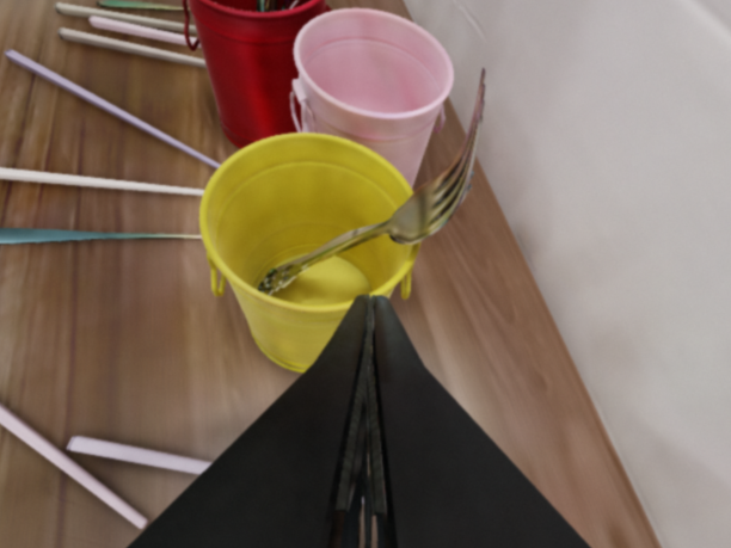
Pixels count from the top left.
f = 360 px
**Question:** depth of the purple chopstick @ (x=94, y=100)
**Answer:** about 12 in

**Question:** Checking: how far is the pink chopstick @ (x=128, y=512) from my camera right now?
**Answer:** about 7 in

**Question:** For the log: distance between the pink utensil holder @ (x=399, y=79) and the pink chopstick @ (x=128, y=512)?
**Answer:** about 12 in

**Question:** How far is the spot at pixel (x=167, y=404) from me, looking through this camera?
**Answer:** about 9 in

